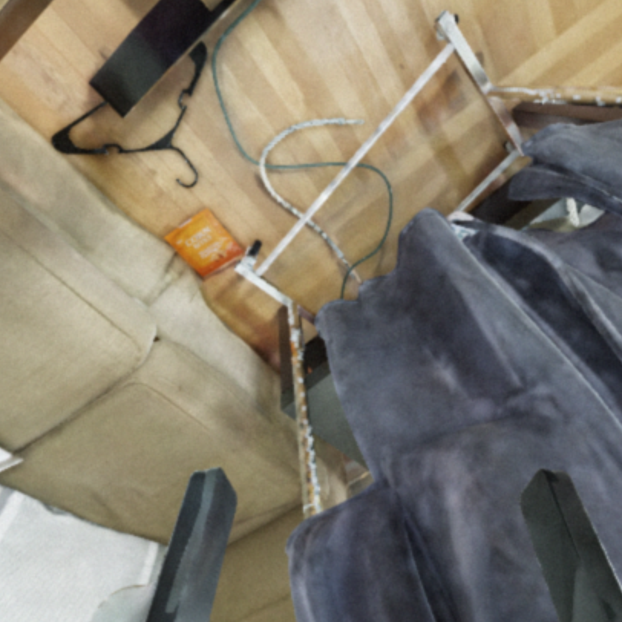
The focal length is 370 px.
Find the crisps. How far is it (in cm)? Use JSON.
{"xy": [196, 247], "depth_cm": 100.3}
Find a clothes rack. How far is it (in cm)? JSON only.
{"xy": [581, 95], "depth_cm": 57.9}
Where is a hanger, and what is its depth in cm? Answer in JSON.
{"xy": [72, 149], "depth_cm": 85.5}
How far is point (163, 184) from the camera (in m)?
0.932
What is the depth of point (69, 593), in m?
0.805
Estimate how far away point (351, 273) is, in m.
1.154
